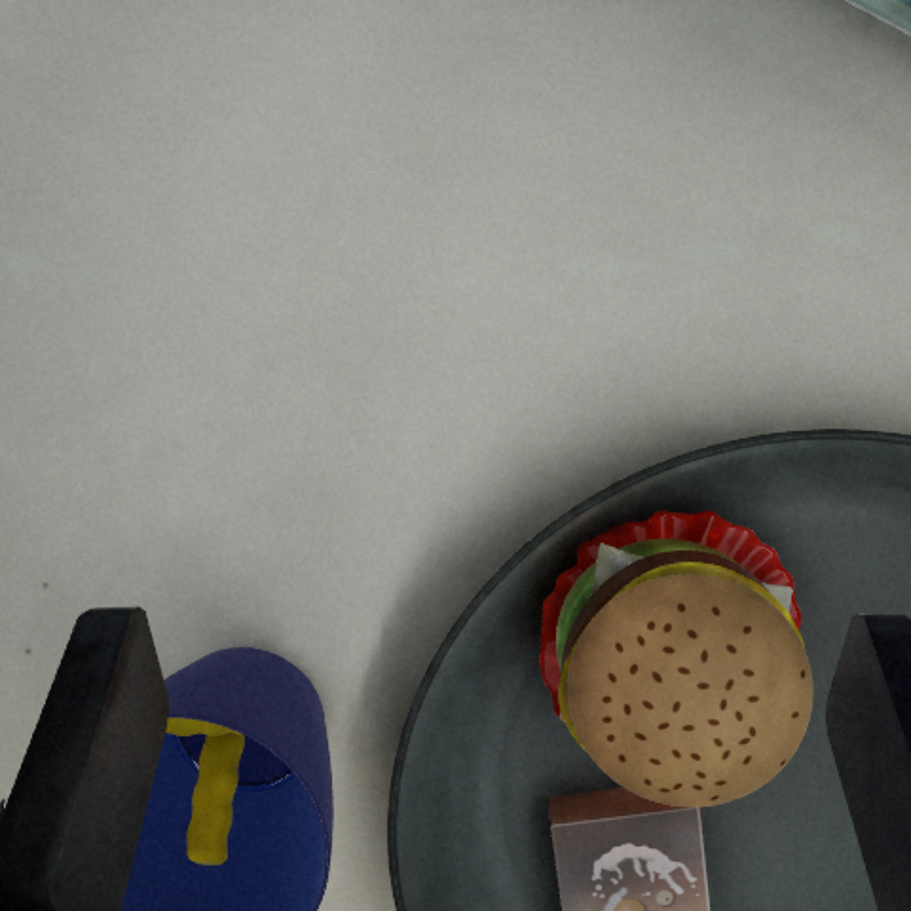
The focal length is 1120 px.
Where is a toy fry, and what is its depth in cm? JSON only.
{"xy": [226, 752], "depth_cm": 34.3}
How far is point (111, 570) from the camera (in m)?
0.358
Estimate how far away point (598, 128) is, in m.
0.328
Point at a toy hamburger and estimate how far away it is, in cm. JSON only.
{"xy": [655, 648], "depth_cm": 28.4}
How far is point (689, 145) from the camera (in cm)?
32.9
